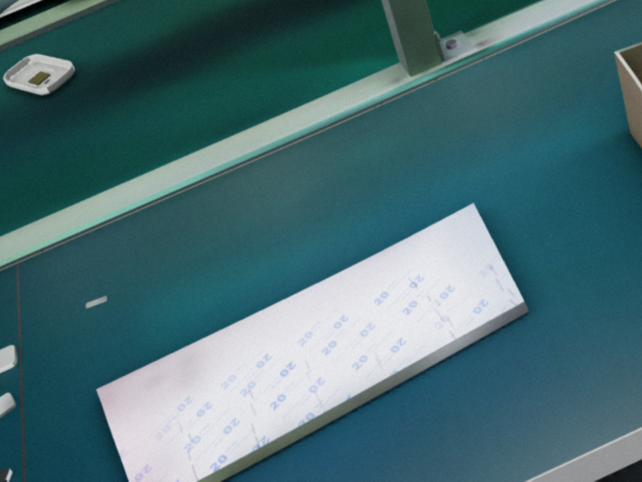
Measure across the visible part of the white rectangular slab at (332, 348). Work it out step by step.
Actual size ≈ 31.1 cm
Edges: (119, 454), (505, 264)
Size in pixels = √((505 - 119)² + (454 - 264)²) = 430 px
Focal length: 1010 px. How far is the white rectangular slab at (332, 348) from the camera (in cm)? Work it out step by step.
Depth = focal length · actual size / size in pixels = 1010 · 31.1 / 430 = 73.0 cm
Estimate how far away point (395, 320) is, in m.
0.738
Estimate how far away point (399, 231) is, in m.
0.828
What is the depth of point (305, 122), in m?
0.967
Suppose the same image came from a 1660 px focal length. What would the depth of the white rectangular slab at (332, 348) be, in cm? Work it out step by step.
Depth = focal length · actual size / size in pixels = 1660 · 31.1 / 430 = 120.1 cm
